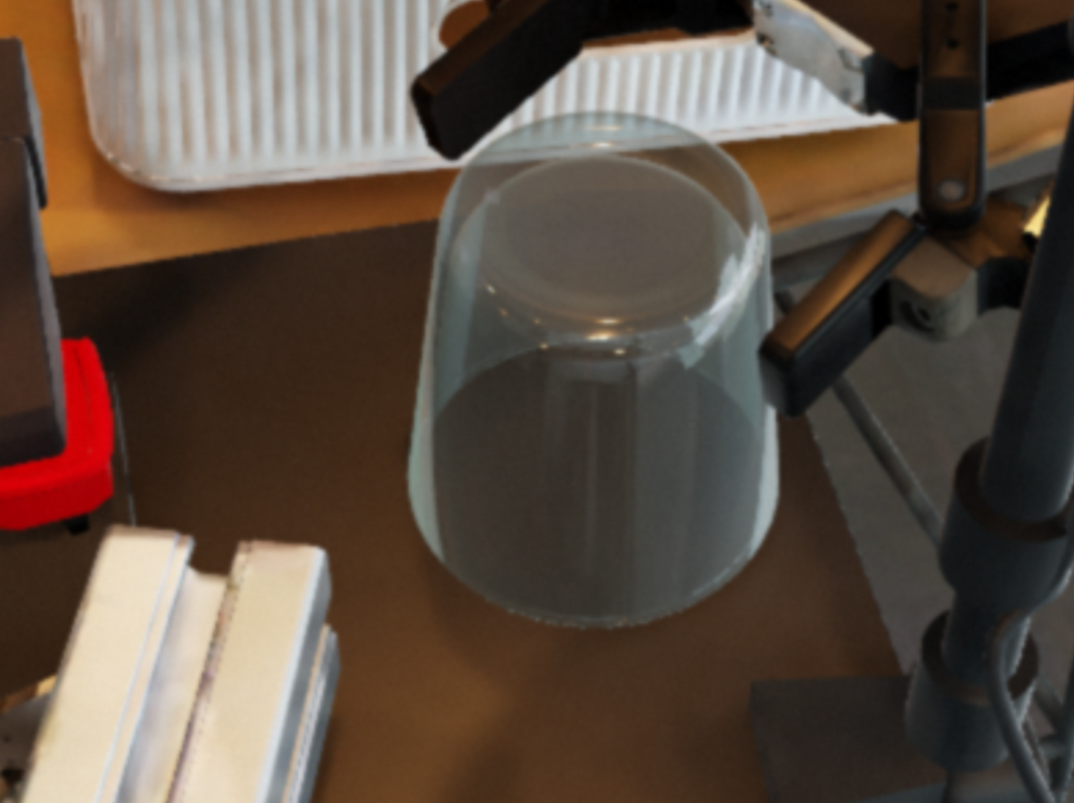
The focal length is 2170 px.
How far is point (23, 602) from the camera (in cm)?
41.4
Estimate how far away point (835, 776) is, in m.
0.396
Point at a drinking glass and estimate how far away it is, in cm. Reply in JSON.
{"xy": [628, 357], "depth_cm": 37.9}
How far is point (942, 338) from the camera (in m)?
0.387
